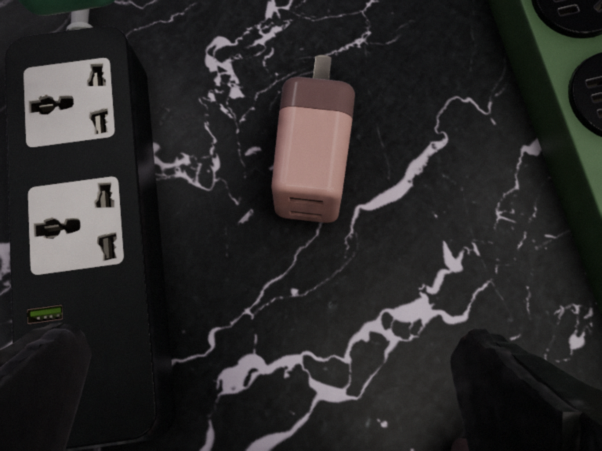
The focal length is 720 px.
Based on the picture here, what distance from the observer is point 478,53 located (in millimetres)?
311

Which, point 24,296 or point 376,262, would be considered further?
point 376,262

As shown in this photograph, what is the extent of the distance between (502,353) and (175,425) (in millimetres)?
179

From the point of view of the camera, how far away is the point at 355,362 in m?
0.277

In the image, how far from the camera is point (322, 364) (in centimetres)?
27.7

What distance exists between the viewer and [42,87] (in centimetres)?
27.4

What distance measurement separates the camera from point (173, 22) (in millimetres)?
315

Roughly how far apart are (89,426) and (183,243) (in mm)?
81

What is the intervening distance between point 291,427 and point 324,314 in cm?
4.5

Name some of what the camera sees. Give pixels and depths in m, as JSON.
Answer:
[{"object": "black socket strip", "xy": [66, 214], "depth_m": 0.260}, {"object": "pink block", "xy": [302, 115], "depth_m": 0.258}]

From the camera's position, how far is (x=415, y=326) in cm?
28.0

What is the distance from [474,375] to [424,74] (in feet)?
0.658

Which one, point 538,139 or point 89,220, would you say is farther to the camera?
point 538,139

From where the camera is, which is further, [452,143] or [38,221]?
[452,143]

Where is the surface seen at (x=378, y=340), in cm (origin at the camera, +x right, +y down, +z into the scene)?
(3.0, 4.5, 27.9)

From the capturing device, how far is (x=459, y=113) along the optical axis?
0.996 ft

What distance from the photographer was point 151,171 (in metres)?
0.289

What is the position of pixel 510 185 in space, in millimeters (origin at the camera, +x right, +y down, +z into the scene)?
(86, -17, 295)
